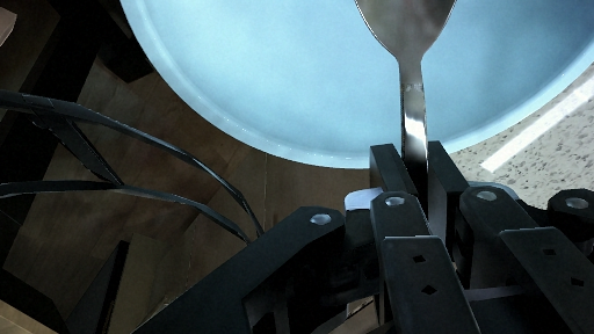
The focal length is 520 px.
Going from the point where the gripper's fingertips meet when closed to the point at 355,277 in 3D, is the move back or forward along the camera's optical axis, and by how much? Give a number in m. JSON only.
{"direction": "back", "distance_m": 0.045}

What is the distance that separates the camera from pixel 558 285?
85 mm

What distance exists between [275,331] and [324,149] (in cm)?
13.9

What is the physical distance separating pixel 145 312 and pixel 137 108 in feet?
2.154

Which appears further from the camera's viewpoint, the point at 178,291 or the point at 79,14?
the point at 178,291

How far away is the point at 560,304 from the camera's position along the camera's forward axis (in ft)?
0.264

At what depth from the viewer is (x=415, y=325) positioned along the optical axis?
0.079 meters

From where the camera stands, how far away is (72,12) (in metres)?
1.054

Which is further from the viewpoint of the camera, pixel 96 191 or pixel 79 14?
pixel 96 191

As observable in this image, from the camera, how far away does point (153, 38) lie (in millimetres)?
190

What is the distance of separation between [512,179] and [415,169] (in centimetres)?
24.8

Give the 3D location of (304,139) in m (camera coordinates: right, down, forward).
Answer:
(0.003, -0.013, 0.237)

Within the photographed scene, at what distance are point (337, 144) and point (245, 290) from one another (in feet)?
0.496

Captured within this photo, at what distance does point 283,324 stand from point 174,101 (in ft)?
4.381

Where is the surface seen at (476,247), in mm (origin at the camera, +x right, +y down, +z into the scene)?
(40, 18, 115)

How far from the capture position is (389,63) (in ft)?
0.841

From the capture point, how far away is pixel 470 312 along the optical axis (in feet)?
0.265

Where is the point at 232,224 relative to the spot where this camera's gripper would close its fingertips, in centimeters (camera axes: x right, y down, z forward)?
(-5.2, 1.4, -3.2)

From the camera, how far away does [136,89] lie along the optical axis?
135.5cm

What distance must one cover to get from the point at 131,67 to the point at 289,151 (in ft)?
3.520

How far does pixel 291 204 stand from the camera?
1023 mm

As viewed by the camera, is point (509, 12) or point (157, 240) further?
point (157, 240)

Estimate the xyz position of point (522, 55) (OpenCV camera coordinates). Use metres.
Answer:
(0.098, -0.049, 0.224)

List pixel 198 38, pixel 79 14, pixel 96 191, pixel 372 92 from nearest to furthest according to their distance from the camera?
pixel 198 38 < pixel 372 92 < pixel 79 14 < pixel 96 191

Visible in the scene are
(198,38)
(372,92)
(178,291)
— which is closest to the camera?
(198,38)

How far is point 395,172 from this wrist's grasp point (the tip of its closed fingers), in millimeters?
26

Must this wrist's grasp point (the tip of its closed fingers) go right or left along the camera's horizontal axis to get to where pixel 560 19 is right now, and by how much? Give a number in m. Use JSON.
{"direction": "right", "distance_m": 0.073}
